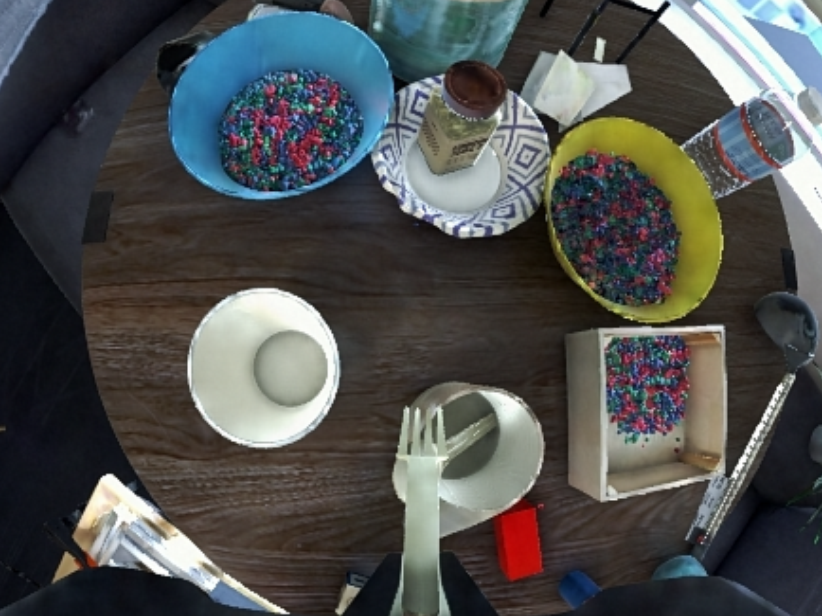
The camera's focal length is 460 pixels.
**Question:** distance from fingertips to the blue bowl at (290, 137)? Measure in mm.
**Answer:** 343 millimeters.

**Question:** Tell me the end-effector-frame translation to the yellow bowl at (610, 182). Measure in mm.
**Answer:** 171 millimeters to the right, 129 millimeters up, 303 millimeters forward.

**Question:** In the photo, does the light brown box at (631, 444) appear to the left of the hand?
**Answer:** No.

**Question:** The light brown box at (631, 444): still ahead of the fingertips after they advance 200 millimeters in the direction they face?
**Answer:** Yes.

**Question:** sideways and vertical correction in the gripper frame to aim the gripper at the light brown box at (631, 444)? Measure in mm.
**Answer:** 191 millimeters to the right, 100 millimeters down.

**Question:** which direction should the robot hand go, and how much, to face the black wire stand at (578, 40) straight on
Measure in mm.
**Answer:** 137 millimeters to the right, 257 millimeters up.

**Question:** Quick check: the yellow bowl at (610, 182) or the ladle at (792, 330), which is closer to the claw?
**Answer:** The yellow bowl.

